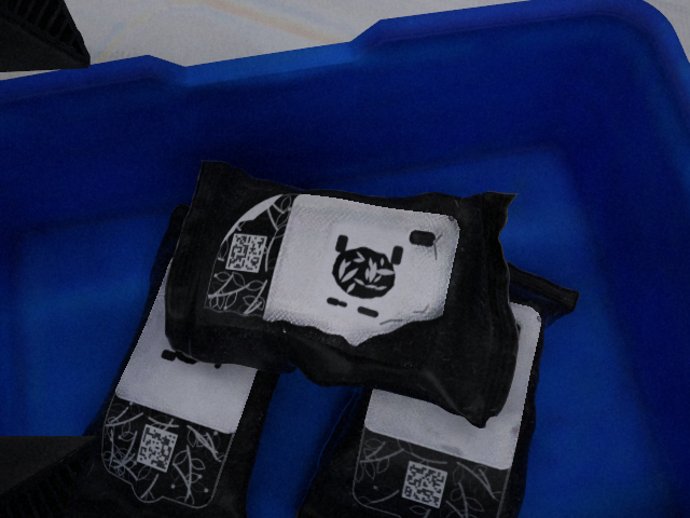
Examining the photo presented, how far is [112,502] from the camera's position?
0.28 metres

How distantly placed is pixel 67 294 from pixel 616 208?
0.25m

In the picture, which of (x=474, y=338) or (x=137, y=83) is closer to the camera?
(x=474, y=338)

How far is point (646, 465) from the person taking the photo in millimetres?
306

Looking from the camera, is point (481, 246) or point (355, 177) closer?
point (481, 246)

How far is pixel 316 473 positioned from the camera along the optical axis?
290 mm

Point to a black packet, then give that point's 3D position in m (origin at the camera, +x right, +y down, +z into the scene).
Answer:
(416,256), at (0.026, -0.001, 0.265)

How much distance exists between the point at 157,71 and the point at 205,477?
6.16 inches

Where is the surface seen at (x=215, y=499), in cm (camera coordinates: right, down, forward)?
(-4.8, 8.9, 27.3)

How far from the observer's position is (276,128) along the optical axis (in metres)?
0.32

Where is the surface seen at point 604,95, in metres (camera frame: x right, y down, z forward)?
(0.112, -0.071, 0.319)

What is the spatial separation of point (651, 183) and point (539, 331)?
0.257 feet

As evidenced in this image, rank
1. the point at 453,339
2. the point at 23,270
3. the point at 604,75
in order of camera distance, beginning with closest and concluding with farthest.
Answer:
the point at 453,339
the point at 604,75
the point at 23,270

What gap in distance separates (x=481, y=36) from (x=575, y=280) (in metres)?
0.12

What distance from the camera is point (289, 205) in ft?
0.92

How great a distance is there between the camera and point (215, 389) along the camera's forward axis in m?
0.28

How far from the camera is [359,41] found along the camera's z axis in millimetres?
296

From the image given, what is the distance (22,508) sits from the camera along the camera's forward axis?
0.14 metres
